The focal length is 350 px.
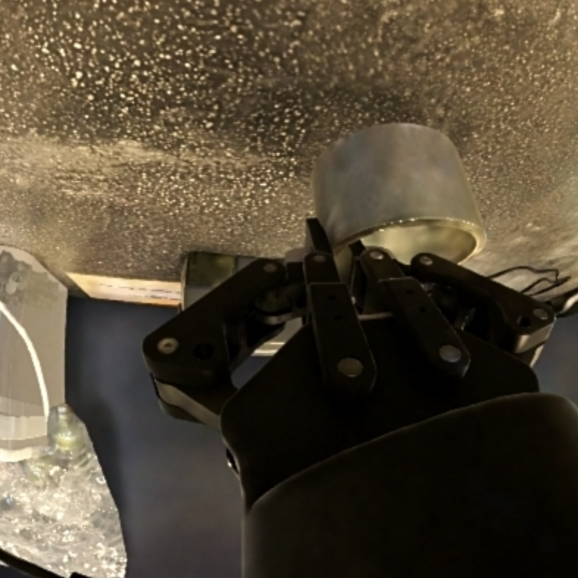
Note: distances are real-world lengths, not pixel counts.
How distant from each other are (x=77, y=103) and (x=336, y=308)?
17.4 cm

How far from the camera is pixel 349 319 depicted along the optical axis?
0.298ft

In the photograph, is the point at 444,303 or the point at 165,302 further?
the point at 165,302

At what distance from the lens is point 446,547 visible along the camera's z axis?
0.029 meters

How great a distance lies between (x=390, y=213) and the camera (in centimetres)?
12.5

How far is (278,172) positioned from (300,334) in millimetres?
159

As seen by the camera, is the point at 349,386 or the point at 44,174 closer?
the point at 349,386

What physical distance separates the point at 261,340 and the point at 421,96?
15.1 cm

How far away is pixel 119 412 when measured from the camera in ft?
1.672

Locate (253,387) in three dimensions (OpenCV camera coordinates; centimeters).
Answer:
(-0.8, 2.3, 8.0)

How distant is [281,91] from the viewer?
0.512 ft

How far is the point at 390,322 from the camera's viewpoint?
100mm

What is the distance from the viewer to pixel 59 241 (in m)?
0.320

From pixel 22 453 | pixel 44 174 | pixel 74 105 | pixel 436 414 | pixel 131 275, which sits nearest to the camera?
pixel 436 414

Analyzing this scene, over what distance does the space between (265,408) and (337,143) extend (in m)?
0.118

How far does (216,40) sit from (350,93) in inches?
2.94

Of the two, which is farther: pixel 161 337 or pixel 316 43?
pixel 316 43

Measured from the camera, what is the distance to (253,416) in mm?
73

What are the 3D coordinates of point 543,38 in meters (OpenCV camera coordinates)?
(0.136, -0.118, 0.111)

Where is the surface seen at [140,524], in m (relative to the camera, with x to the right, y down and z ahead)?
(-0.234, 0.408, 0.462)

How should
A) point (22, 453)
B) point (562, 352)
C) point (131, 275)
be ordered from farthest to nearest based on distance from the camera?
point (562, 352) → point (131, 275) → point (22, 453)

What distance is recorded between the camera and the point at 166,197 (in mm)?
249

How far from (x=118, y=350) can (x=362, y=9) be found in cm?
57.8
